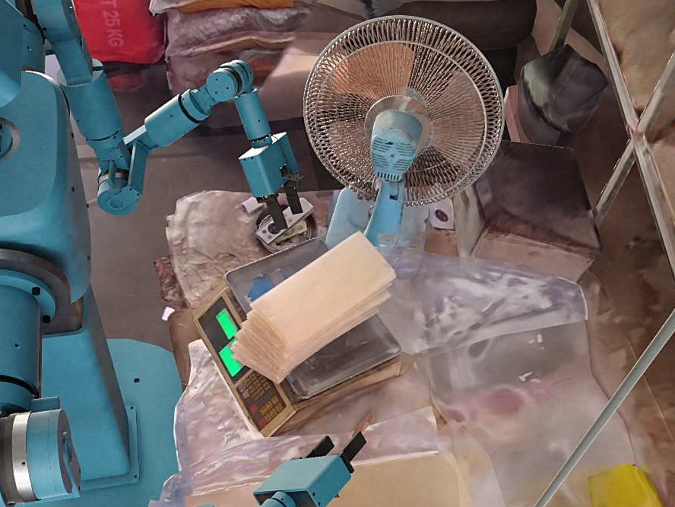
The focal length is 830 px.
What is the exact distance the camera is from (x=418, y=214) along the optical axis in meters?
1.95

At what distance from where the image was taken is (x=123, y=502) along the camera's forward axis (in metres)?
1.72

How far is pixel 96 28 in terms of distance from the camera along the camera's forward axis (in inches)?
107.70

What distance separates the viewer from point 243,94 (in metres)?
1.62

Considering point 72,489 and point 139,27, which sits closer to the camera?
point 72,489

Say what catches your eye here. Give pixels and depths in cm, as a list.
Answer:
- blue electric fan (388, 120): 163.5 cm

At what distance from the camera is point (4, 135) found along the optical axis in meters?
1.07

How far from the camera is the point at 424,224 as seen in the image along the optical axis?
1945 millimetres

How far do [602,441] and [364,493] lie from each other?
1.613ft

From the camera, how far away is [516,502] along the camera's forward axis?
1.53m

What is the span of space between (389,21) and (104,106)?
57.8 cm

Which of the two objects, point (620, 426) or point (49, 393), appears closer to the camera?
point (49, 393)

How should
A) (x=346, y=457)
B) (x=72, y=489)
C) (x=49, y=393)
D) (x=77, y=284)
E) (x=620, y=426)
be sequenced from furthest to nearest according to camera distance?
(x=620, y=426), (x=49, y=393), (x=346, y=457), (x=77, y=284), (x=72, y=489)

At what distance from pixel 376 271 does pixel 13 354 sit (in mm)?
750

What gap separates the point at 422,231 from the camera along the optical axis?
75.84 inches

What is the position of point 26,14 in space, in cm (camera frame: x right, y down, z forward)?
(-49.0, -37.8, 133.0)

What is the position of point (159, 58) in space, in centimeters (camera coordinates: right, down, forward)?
(-59.7, -65.3, 280.7)

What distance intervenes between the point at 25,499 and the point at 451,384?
98.1 cm
